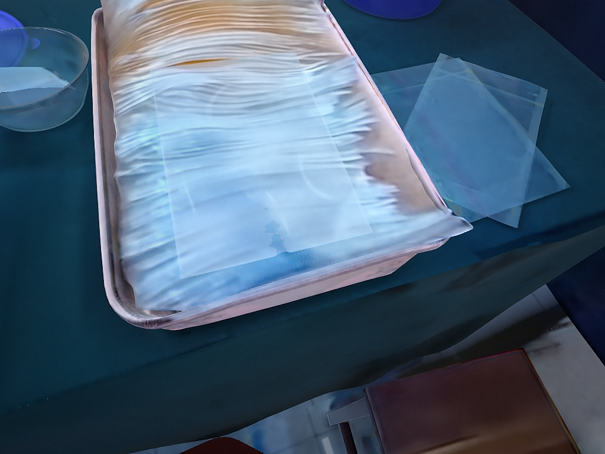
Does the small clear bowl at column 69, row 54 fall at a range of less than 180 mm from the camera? No.
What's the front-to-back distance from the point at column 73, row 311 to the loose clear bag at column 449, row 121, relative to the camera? 132 mm.
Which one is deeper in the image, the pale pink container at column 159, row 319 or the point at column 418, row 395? The point at column 418, row 395.
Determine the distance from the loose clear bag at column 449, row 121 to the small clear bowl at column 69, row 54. 408 mm.
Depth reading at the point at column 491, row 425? 523 mm.
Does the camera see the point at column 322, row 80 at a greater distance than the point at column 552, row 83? No.
